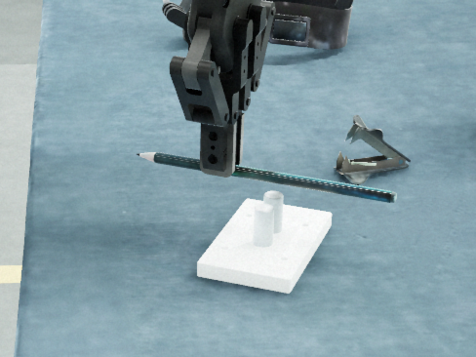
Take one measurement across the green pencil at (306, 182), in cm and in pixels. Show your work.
Physical size ≈ 10.4 cm
Endpoints: (235, 170), (396, 198)
Size in the image = √((396 - 235)² + (198 - 170)²) = 163 px
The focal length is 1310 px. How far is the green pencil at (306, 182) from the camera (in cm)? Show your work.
Distance = focal length × physical size / size in the image = 1310 × 10.4 / 163 = 83.6 cm
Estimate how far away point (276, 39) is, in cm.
114.6
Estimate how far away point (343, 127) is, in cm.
102.8
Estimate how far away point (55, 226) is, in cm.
87.0
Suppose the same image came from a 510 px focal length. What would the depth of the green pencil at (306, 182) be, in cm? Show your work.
Distance = focal length × physical size / size in the image = 510 × 10.4 / 163 = 32.5 cm
